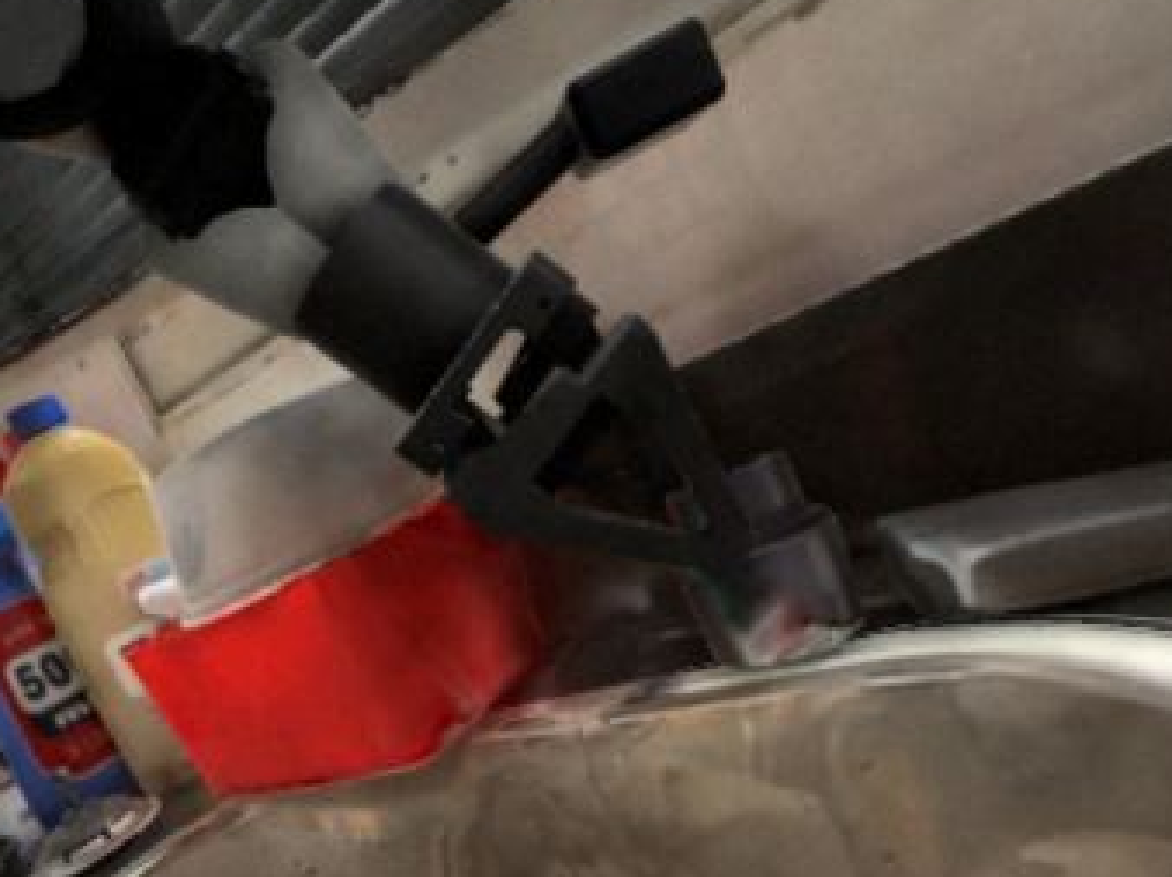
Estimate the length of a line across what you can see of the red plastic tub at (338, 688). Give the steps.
Real size ≈ 18.0 cm
Edge pixels: (187, 749), (526, 583)
Size in pixels = √((526 - 187)² + (749 - 583)²) = 377 px
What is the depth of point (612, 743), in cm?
28.9
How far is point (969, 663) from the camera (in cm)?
21.4
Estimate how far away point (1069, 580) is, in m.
0.210
